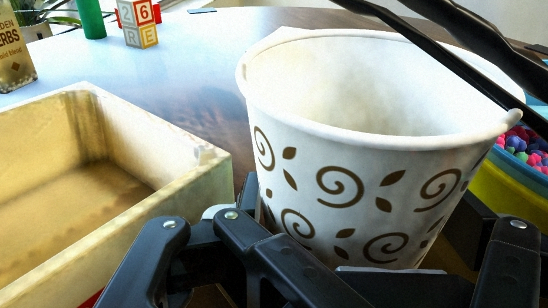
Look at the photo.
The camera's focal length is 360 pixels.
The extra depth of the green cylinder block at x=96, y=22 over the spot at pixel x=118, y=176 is 23.8 cm.
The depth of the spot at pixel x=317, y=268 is 8.4 cm.
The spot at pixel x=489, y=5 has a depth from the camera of 152.1 cm.
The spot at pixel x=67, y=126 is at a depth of 22.6 cm.
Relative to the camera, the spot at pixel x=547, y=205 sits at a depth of 13.4 cm.
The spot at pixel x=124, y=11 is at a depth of 43.2 cm.
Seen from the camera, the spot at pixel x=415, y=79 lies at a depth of 14.8 cm.
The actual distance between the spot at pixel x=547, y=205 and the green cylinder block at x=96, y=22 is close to 51.8 cm.
